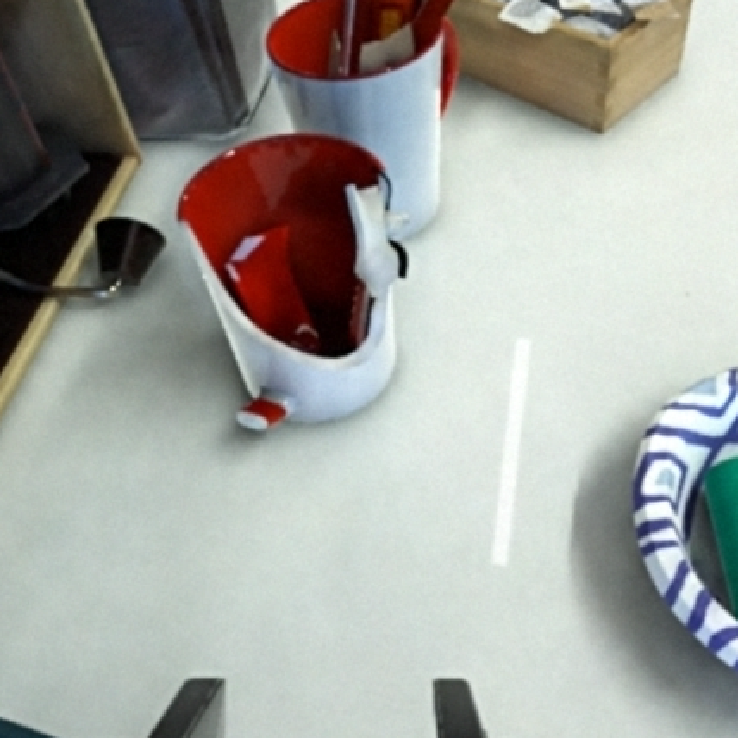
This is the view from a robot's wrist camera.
The depth of the spot at pixel <423, 452> is 0.400 metres.
The camera's distance to the spot at pixel <311, 109> comes out to 0.424 metres.
Of the spot at pixel <38, 735> and the spot at pixel <402, 450>, the camera is closer to the spot at pixel <38, 735>.
